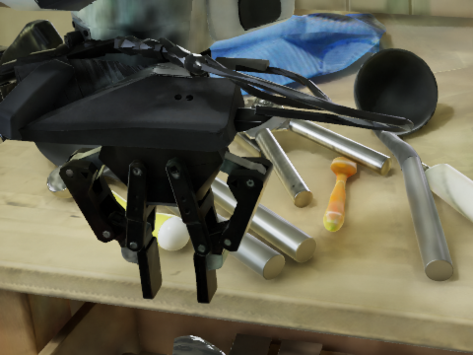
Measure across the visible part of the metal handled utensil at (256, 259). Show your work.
Actual size: about 2.2 cm
Opposite edges: (250, 269), (267, 244)
Size in pixels = sqrt((267 - 250)^2 + (269 - 244)^2) = 30 px
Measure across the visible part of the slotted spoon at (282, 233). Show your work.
Actual size: about 2.2 cm
Opposite edges: (275, 246), (290, 222)
Size in pixels = sqrt((290 - 275)^2 + (246 - 222)^2) = 28 px
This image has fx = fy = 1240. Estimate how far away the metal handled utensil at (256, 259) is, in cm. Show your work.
Depth = focal length * actual size / size in pixels = 1240 * 2.2 / 30 = 90.9 cm
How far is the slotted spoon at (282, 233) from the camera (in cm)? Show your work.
Depth = focal length * actual size / size in pixels = 1240 * 2.2 / 28 = 97.4 cm
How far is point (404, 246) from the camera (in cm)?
97.7
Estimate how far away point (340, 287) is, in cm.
92.5
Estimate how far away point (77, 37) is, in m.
0.721
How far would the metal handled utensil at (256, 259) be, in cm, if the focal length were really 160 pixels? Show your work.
Depth = focal length * actual size / size in pixels = 160 * 2.2 / 30 = 11.7 cm
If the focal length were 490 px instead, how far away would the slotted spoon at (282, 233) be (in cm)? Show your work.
Depth = focal length * actual size / size in pixels = 490 * 2.2 / 28 = 38.5 cm
